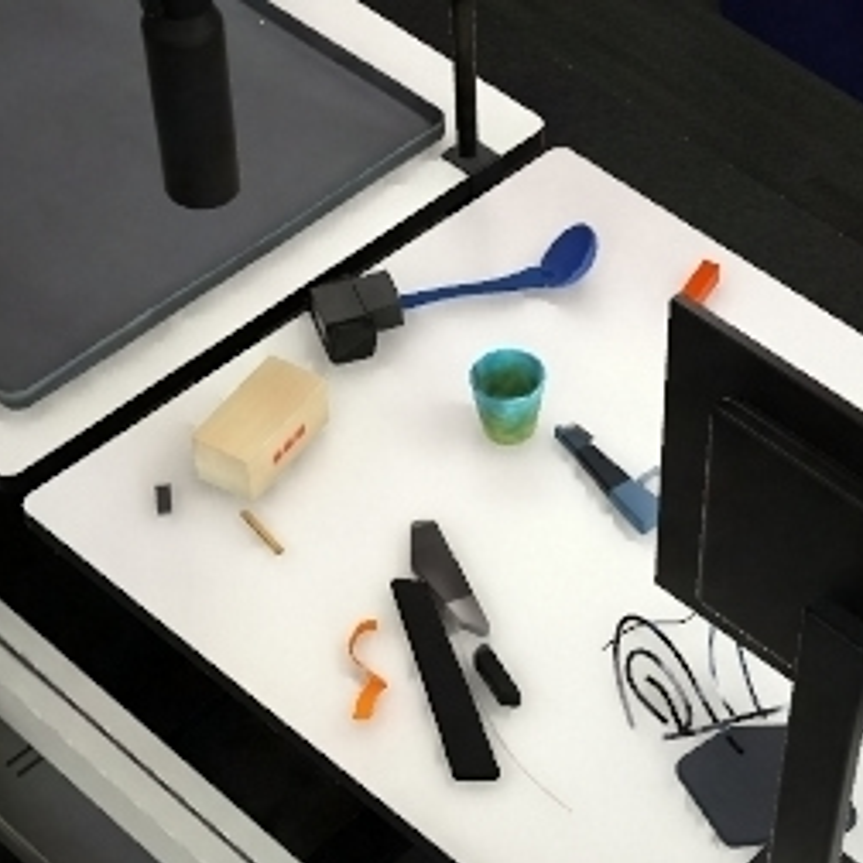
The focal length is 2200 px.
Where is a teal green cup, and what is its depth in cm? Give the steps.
Pixel: (511, 405)
Opposite edges: (508, 349), (508, 444)
Apparent size = 444 - 349 = 95 px
Actual size: about 9.5 cm
Distance from the camera = focal length * actual size / apparent size = 2200 * 9.5 / 95 = 220.0 cm
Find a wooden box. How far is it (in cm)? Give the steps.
Pixel: (258, 419)
Opposite edges: (210, 482), (309, 373)
Apparent size = sqrt((309 - 210)^2 + (482 - 373)^2) = 147 px
Actual size: about 14.5 cm
Distance from the camera = focal length * actual size / apparent size = 2200 * 14.5 / 147 = 217.0 cm
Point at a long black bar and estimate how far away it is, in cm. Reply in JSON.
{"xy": [467, 727], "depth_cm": 199.1}
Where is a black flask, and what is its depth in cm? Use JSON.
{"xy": [200, 124], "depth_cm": 204.7}
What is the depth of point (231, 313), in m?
2.300
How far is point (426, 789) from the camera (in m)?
1.961
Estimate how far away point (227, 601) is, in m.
2.077
